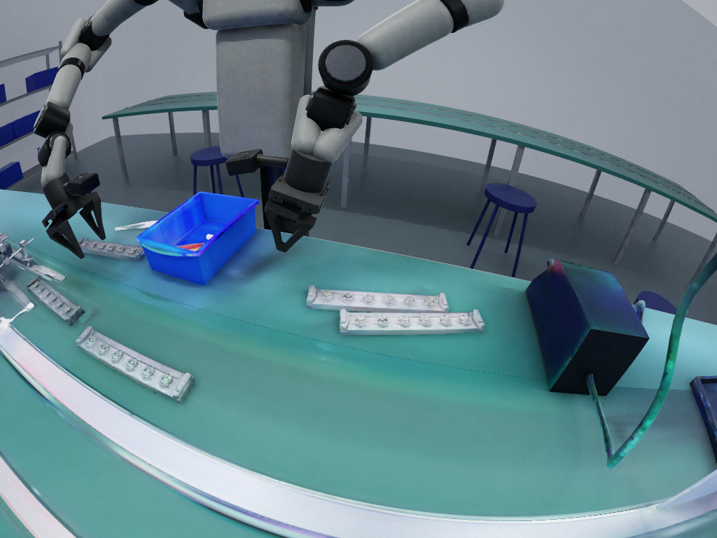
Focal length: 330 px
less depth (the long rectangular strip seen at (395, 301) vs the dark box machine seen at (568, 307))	The dark box machine
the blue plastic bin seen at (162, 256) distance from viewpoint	19.1 inches
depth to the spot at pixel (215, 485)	10.0 inches
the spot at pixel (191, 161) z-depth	72.7 inches
